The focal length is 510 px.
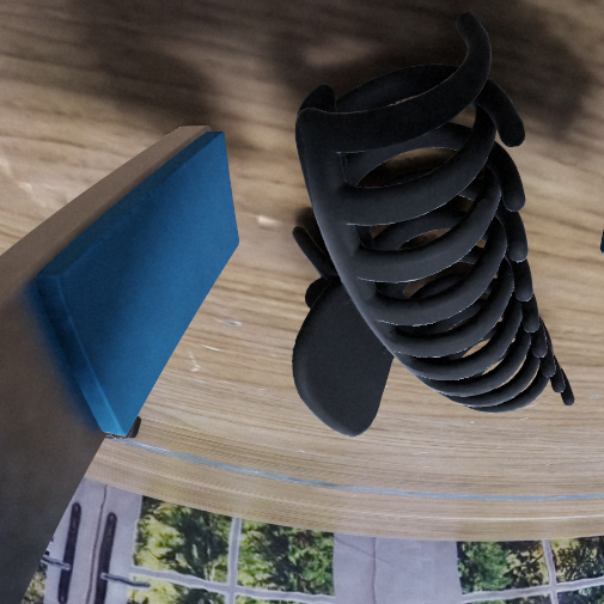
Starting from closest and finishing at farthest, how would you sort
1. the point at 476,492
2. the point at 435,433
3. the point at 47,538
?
1. the point at 47,538
2. the point at 435,433
3. the point at 476,492

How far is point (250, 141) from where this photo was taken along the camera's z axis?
0.346ft

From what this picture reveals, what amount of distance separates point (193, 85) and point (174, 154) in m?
0.033

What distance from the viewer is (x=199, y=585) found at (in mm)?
531

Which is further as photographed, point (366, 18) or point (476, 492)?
point (476, 492)

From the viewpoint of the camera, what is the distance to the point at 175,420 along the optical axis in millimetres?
279

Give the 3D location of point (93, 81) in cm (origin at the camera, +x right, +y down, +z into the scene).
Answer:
(-4.8, -4.5, 9.9)

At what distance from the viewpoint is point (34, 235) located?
5.1cm

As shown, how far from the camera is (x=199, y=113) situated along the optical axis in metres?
0.101

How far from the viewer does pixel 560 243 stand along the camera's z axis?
114 mm

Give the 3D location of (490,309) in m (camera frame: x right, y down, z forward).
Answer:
(0.036, 0.002, 0.094)

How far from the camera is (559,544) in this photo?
0.579m

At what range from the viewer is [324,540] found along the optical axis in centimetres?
57.8

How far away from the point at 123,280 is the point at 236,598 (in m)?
0.591

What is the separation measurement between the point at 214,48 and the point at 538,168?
0.072 m

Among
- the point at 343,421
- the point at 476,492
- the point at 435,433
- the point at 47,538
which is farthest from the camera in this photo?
the point at 476,492

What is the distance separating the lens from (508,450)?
0.251 meters

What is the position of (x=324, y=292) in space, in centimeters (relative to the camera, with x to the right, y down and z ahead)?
(0.5, -0.2, 10.1)

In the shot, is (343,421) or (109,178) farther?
(343,421)

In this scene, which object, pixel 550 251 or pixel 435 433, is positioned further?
pixel 435 433

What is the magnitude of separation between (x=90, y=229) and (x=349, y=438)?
0.728ft

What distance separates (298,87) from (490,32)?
0.038 meters

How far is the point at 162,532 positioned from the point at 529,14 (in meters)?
0.628
